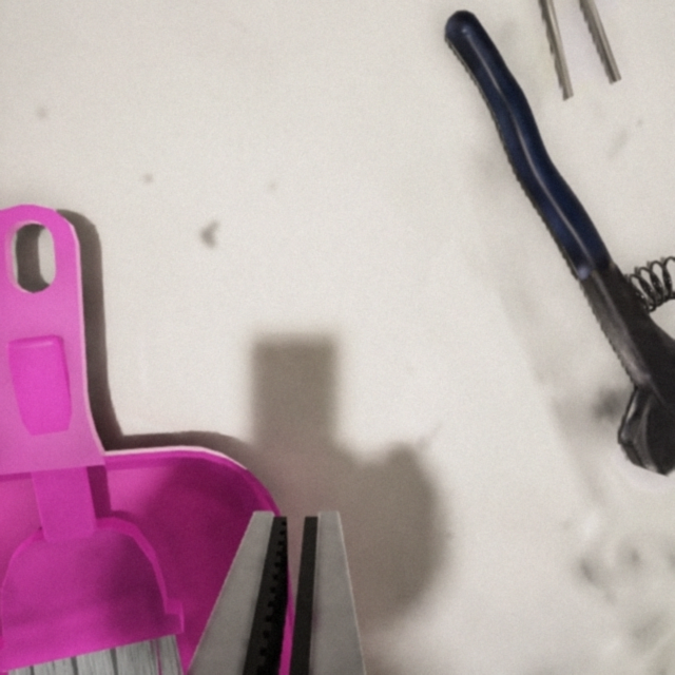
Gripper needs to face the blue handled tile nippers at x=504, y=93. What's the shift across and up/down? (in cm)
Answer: right: 6.3 and up: 11.1
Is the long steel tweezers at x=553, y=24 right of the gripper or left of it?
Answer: right
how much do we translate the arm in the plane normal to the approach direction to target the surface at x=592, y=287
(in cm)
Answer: right: 9.5 and up: 4.9
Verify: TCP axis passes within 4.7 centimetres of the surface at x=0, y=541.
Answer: no
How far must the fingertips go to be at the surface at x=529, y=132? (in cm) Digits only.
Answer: 15.3
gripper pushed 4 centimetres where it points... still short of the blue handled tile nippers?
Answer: yes
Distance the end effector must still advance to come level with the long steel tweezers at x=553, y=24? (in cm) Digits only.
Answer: 10.4
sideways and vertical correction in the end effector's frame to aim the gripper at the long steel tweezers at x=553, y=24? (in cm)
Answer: right: 8.0 and up: 13.4
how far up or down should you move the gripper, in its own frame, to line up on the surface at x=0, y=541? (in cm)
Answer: down: 2.0
